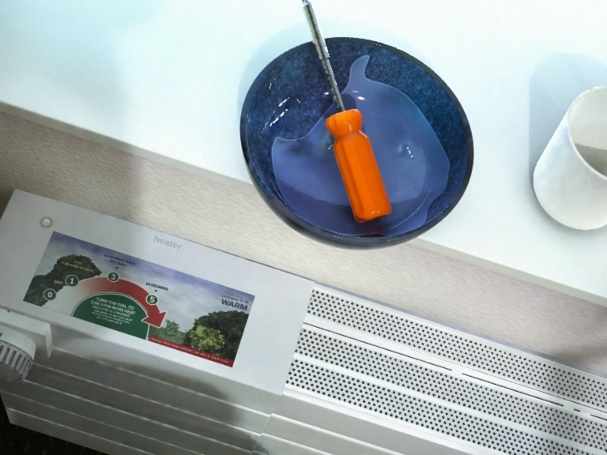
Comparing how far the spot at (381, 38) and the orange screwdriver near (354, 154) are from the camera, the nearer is the orange screwdriver near (354, 154).
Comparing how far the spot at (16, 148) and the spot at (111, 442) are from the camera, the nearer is the spot at (16, 148).
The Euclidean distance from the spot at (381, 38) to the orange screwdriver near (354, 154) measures 17.1 centimeters.
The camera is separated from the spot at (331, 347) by 96.7 centimeters.
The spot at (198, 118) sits 85.8 centimeters from the camera.
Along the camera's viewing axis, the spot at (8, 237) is 96.1 centimeters out.
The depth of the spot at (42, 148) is 90.6 centimeters.
